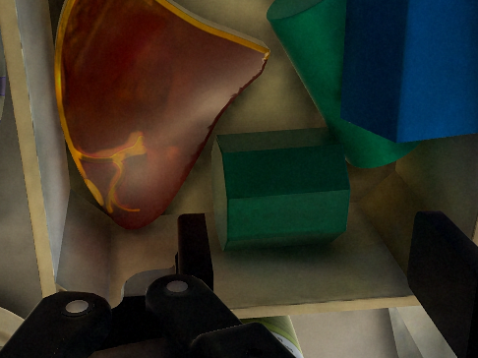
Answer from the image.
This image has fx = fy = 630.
Vertical TCP aim correction toward the reddish-brown toy at (x=132, y=58) (wrist cam):
up
fingertips to the green block at (x=310, y=193) along approach axis (cm):
2.9
the spot at pixel (x=79, y=101) separation from fingertips (cm):
8.2
left/right shift for the reddish-brown toy at (x=132, y=58) (cm; positive means right):
-4.8
the green block at (x=310, y=193) side-to-side offset relative to the gripper (cm; positive means right):
0.7
forward distance from the gripper tips along the gripper's pointing direction to the reddish-brown toy at (x=132, y=58) (cm):
4.3
